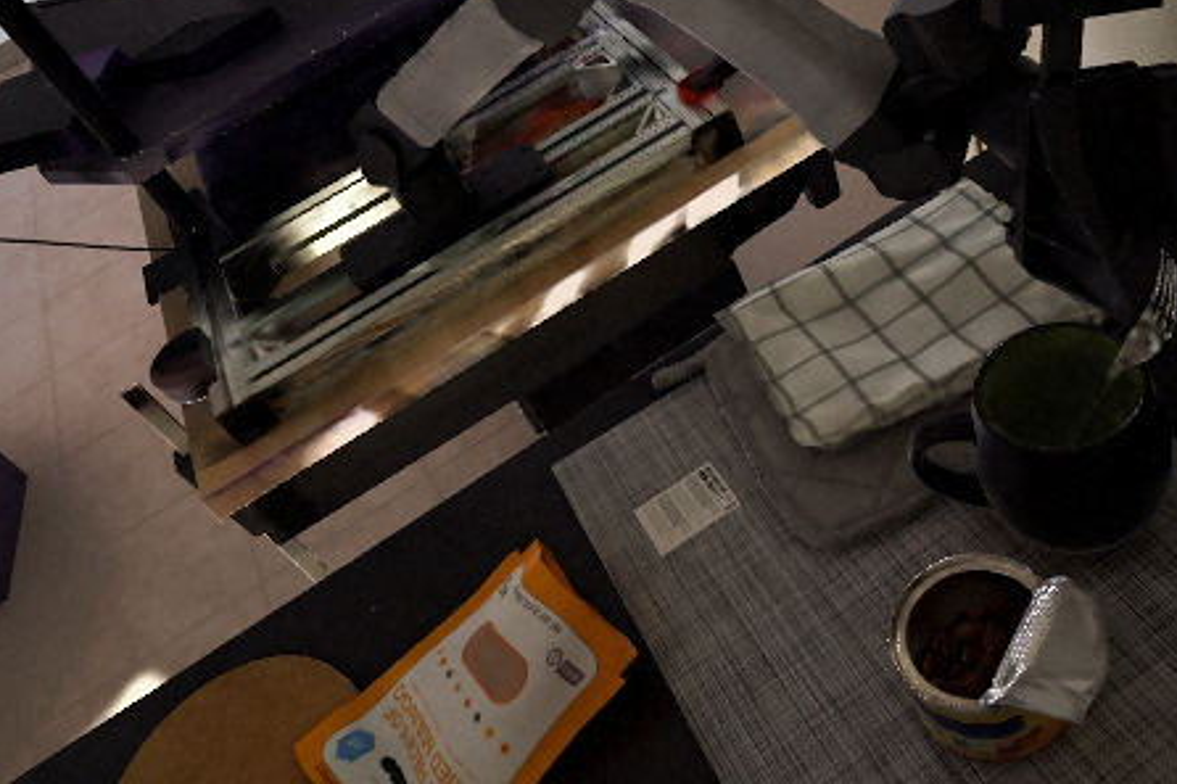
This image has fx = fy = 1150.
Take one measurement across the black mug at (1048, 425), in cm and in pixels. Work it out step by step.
Actual span ≈ 11.3 cm
Opposite edges: (973, 385), (1168, 488)
Apparent span = sqrt((1168 - 973)^2 + (488 - 385)^2) = 221 px
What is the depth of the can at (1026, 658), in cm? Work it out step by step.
Actual span ≈ 10.2 cm
Opposite edges: (891, 658), (1107, 658)
Apparent span = 1107 - 891 = 216 px
Distance from the camera = focal length * actual span / apparent span = 1150 * 10.2 / 216 = 54.3 cm
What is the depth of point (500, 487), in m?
0.823
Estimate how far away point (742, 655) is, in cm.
66.8
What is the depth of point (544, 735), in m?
0.651
